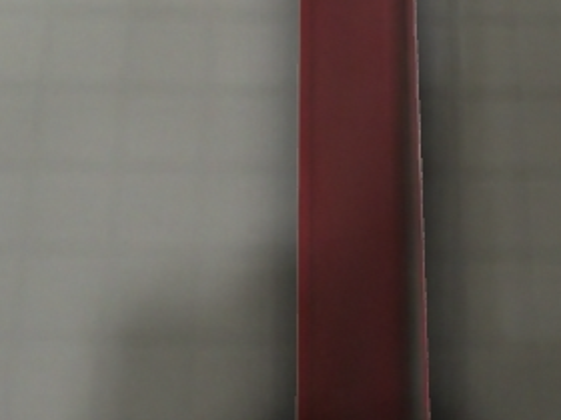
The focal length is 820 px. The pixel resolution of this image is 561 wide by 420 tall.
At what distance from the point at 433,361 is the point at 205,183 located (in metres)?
0.04

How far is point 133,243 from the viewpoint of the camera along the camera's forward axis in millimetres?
122

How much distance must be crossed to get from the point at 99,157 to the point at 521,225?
2.49 inches

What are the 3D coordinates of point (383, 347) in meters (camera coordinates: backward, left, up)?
(-0.108, -0.014, -0.018)

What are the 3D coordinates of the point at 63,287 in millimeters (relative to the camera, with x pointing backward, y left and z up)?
(-121, 31, -11)

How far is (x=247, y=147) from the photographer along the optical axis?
12.4 centimetres

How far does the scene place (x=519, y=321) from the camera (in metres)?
0.11

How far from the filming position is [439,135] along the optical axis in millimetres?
122

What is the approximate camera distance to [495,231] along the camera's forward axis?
11.7 centimetres

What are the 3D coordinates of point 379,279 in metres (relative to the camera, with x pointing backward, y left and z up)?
(-0.110, -0.013, -0.009)

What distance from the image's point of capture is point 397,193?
113 mm

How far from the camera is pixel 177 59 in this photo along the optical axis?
129 millimetres

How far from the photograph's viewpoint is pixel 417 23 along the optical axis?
12.7 centimetres

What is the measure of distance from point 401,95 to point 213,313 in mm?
41

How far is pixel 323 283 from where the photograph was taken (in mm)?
111

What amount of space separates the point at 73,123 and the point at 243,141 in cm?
2.6
